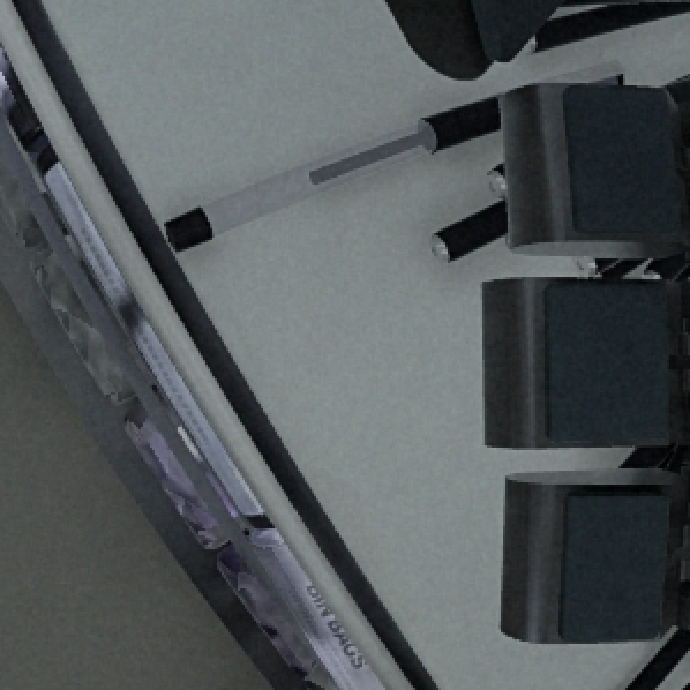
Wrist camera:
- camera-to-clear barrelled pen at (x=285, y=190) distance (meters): 0.178
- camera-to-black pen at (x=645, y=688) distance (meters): 0.229
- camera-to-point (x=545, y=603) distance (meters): 0.098
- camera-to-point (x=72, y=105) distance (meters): 0.173
